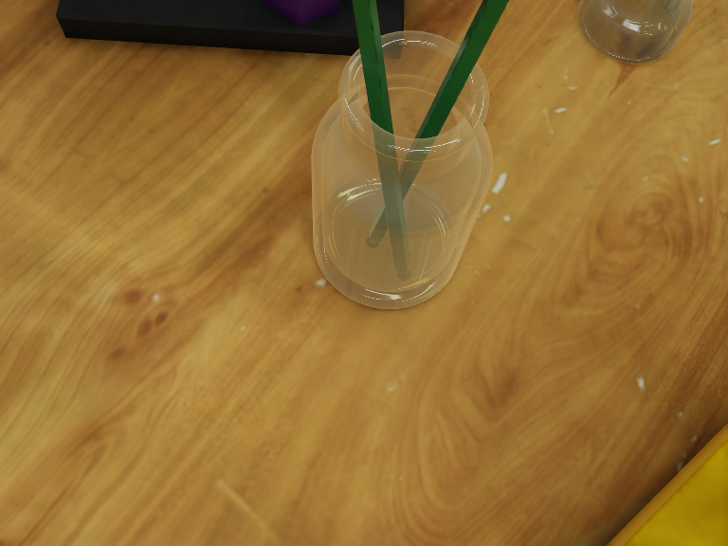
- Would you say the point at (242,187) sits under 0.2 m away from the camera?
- no
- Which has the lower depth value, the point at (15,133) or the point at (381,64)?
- the point at (381,64)
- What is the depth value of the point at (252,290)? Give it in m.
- approx. 0.244 m
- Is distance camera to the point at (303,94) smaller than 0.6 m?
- yes
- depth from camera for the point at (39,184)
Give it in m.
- approx. 0.254 m
